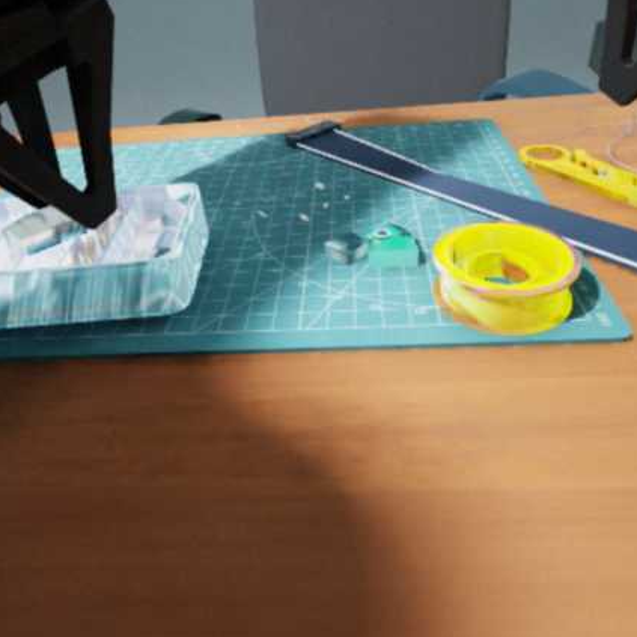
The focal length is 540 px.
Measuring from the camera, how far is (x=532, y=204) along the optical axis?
0.821 ft

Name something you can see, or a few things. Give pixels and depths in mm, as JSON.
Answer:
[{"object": "green cutting mat", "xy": [365, 309], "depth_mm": 201}, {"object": "yellow wire stripper", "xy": [586, 170], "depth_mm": 275}, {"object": "yellow spool", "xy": [545, 286], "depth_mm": 175}]

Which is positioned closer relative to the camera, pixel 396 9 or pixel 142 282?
pixel 142 282

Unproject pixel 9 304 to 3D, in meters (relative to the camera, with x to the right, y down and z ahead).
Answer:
(-0.117, -0.006, 0.203)

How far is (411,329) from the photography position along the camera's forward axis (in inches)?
7.50

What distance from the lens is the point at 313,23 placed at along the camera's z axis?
793 millimetres

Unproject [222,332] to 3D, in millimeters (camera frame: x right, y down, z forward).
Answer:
(-35, 4, 197)

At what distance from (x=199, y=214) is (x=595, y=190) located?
0.622 feet

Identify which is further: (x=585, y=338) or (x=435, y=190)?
(x=435, y=190)

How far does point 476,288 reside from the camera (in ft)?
0.582

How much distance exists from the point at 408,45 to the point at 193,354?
0.765m

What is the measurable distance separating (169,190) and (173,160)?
10.1cm

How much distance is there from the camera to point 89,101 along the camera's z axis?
185 millimetres

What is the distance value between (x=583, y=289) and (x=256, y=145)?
0.739 ft

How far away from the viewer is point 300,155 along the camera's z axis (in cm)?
32.6

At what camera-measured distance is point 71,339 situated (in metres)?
0.201

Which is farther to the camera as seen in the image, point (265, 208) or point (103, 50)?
point (265, 208)

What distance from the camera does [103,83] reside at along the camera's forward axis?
18.4 centimetres
